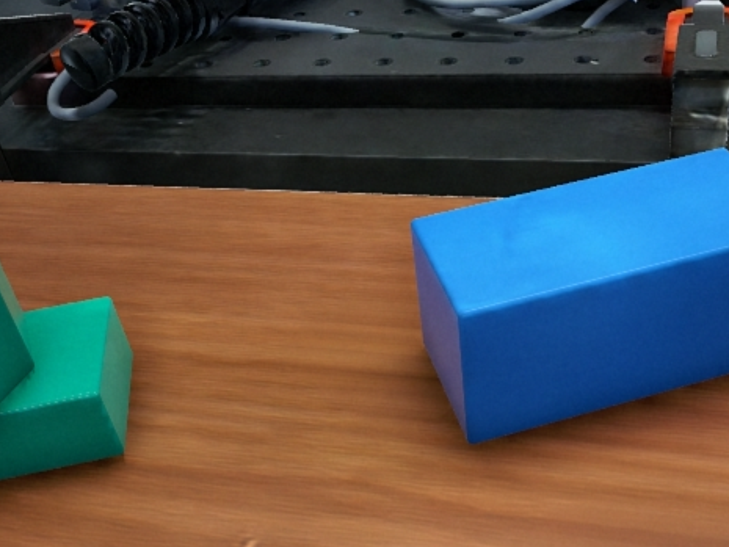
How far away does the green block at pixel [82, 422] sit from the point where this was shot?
15.3 centimetres
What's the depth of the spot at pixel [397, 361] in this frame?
16.9 centimetres
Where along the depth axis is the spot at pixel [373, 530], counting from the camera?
13.9 centimetres
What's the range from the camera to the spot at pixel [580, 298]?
13.5 centimetres
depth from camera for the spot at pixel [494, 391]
14.2 centimetres
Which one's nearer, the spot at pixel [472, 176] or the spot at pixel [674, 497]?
The spot at pixel [674, 497]
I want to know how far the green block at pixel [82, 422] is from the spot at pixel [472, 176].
19.3 centimetres
